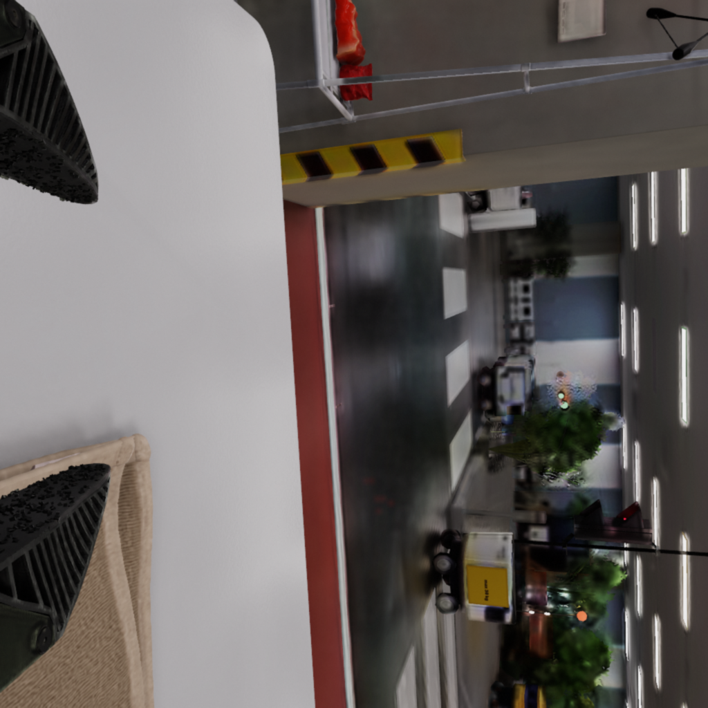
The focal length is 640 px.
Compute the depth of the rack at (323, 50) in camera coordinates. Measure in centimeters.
175.1 cm.

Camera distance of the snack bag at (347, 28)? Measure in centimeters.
180.8 cm.

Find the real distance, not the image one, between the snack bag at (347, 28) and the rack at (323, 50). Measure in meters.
0.127 m.

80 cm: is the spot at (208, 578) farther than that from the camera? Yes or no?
No.

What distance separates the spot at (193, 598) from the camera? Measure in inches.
18.1 in.

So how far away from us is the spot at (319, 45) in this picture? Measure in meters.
1.703 m.

